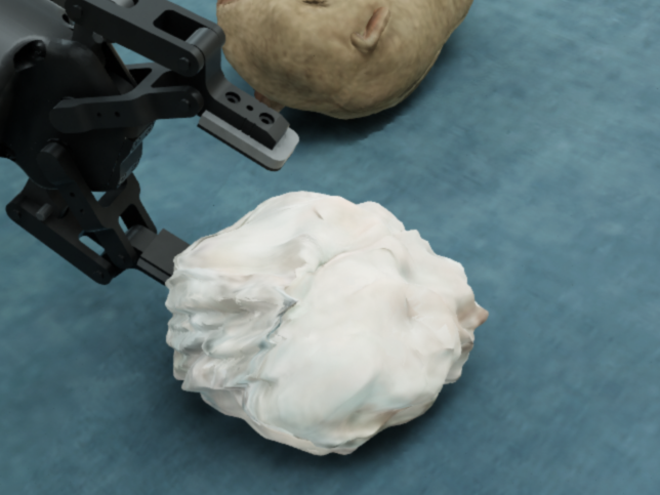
If I'm looking through this camera, how far away is the point at (428,29) (inches)? about 25.9 in
how far away is the point at (596,417) from the camera in this shot
(in inches) about 18.8 in
Find which of the point at (203,170) and the point at (475,383) lies farther from the camera. the point at (203,170)
In this picture, how far from the camera is the point at (577,246) (inches)? about 22.6 in
Which lies at a shorter distance from the camera: the point at (111,33) or the point at (197,138)? the point at (111,33)
Estimate how far the point at (111,33) lies from the point at (197,138) in the physical scene. (in inches) about 9.6 in
